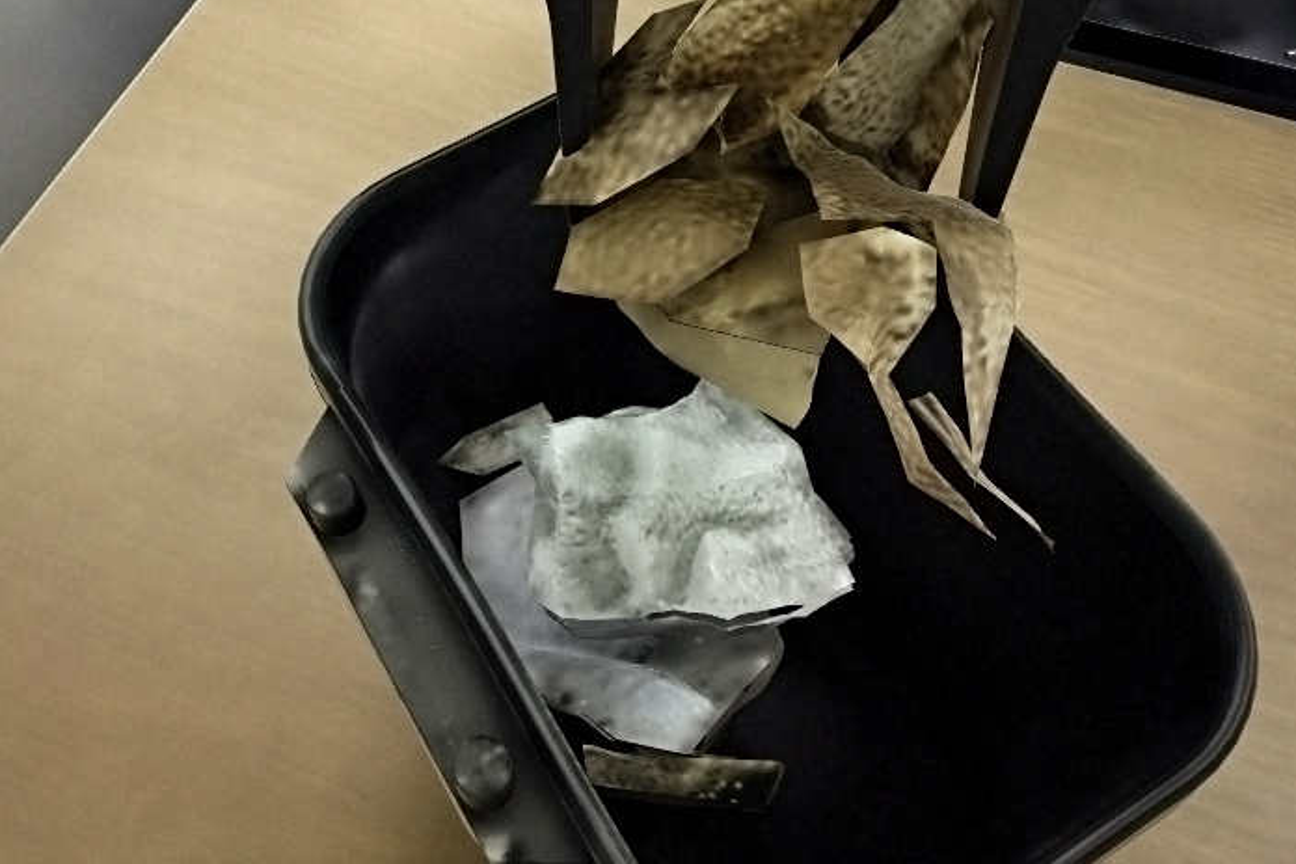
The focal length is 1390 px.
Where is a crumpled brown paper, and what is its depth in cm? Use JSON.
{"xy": [714, 222], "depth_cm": 22.5}
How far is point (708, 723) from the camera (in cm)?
29.3
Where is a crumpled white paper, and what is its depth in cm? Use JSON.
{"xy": [650, 524], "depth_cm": 28.8}
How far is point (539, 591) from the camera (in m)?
0.292
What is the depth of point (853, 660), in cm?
40.5
